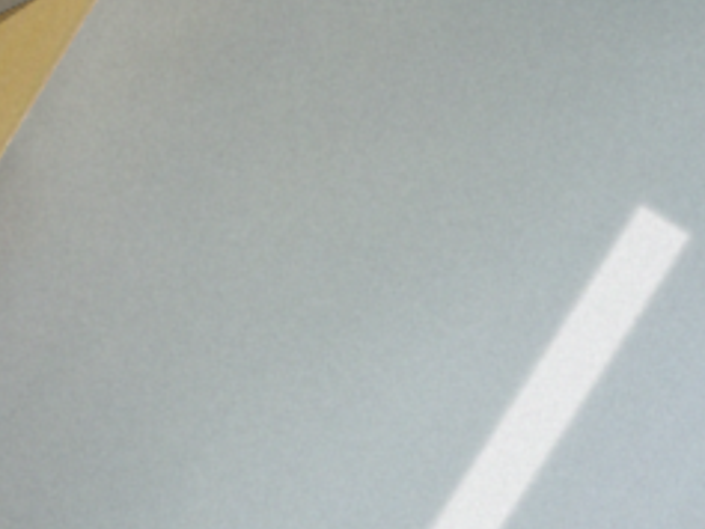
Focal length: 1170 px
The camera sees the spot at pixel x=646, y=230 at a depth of 304 millimeters.
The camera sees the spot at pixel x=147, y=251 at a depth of 315 millimeters.
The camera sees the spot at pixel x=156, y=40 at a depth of 308 millimeters.
